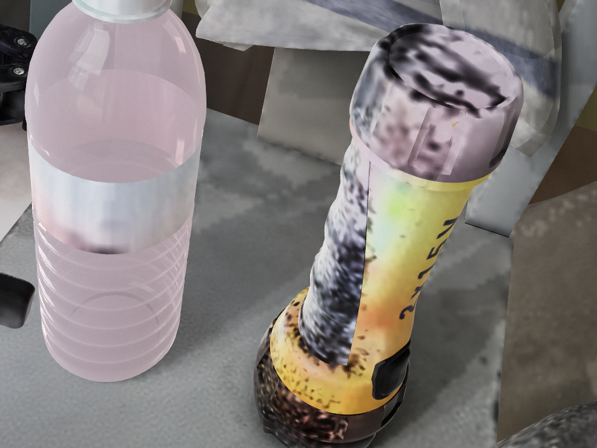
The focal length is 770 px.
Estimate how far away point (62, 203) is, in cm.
26.9
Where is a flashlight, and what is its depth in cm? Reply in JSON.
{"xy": [396, 227], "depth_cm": 25.2}
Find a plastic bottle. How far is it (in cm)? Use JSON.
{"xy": [132, 239], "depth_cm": 28.1}
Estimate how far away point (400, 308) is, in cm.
28.7
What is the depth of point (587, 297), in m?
0.62
